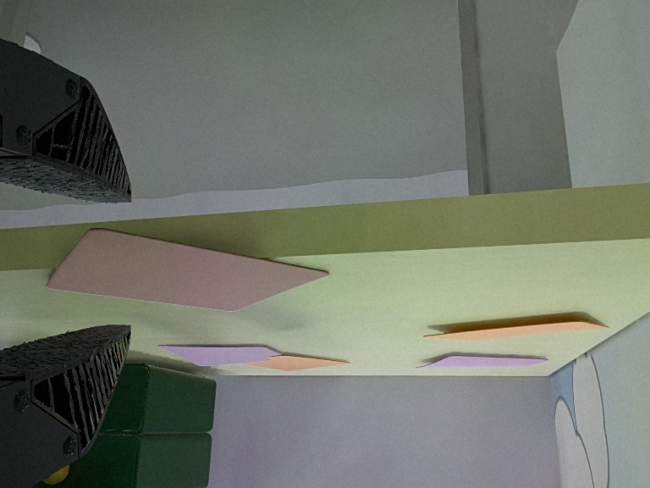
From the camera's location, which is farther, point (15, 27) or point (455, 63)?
point (455, 63)

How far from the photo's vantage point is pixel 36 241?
0.821 ft

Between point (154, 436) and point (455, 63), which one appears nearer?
point (154, 436)

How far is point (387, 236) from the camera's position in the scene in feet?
0.69

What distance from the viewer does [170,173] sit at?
6.362ft

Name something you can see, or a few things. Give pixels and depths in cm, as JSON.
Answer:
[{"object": "brown card", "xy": [151, 263], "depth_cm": 22.6}, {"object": "orange card", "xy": [278, 361], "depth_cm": 57.7}, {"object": "purple card", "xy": [443, 363], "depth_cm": 53.9}]

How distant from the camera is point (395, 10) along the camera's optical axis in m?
1.15

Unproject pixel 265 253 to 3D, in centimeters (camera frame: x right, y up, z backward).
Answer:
(-2.3, -0.4, -22.1)

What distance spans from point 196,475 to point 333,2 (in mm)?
900

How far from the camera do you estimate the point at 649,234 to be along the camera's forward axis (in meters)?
0.19

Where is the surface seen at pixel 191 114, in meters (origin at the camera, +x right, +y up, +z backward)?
(-0.370, 0.358, -1.562)

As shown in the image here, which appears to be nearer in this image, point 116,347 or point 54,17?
point 116,347

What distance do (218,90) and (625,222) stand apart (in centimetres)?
136.1

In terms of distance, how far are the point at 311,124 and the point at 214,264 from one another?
4.637ft

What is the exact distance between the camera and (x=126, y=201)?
191 millimetres

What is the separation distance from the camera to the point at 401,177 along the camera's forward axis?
193.3cm

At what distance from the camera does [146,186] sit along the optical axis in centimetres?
205.8

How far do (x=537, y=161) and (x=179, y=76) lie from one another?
1279 millimetres
